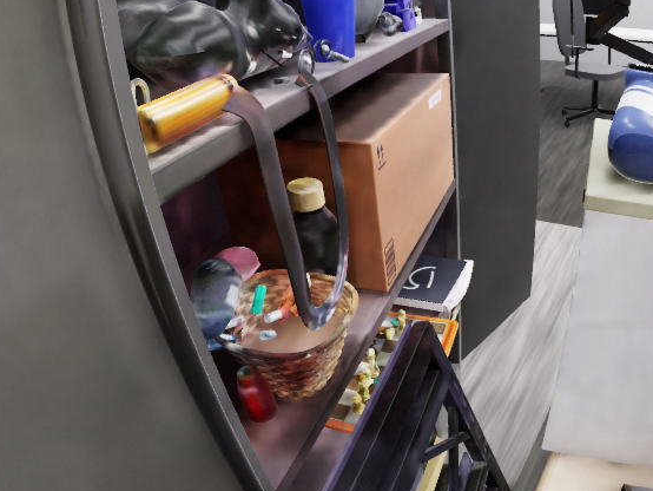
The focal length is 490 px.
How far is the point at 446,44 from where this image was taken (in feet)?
3.229

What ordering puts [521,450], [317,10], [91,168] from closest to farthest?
1. [91,168]
2. [317,10]
3. [521,450]

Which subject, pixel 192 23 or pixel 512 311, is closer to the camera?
pixel 192 23

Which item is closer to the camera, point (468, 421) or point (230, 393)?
point (230, 393)

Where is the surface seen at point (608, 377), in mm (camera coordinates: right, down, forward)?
(126, 65, 194)

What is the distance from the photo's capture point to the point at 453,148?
43.60 inches

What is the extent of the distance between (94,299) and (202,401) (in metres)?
0.129

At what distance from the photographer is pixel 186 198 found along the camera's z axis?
3.101 ft

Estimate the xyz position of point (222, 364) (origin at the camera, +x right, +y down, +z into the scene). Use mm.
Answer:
(-158, 178, 711)

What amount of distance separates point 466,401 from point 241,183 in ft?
1.674

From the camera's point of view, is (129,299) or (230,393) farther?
(230,393)

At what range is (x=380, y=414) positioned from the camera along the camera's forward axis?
0.549 metres

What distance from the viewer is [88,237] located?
0.282 metres

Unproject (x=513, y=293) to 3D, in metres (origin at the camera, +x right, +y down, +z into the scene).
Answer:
(0.641, 0.177, 1.606)

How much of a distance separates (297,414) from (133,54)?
0.460m

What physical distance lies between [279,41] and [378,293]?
454 mm

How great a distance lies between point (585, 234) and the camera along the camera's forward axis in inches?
6.62

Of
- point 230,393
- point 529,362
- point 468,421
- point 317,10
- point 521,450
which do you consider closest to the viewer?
point 317,10

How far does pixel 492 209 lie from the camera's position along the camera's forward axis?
1.338m

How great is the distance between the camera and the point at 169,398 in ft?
1.174

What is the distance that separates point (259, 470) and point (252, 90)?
402mm

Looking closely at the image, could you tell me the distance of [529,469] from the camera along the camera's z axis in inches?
47.30

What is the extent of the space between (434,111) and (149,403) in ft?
2.557
